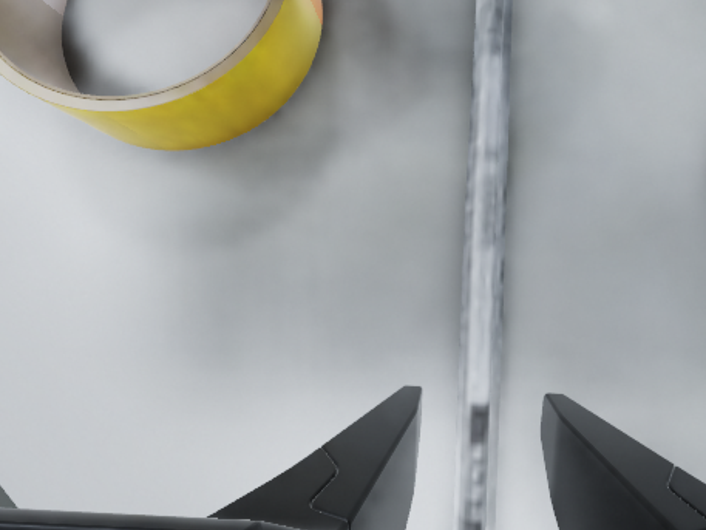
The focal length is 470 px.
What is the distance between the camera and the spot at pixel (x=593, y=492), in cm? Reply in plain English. 6.6 centimetres from the camera.
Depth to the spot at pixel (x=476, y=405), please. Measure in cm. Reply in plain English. 12.8 centimetres or so.
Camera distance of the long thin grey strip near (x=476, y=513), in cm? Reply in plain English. Roughly 12.5 centimetres.
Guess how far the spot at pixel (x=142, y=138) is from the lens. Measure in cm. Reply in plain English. 15.2 centimetres, roughly.
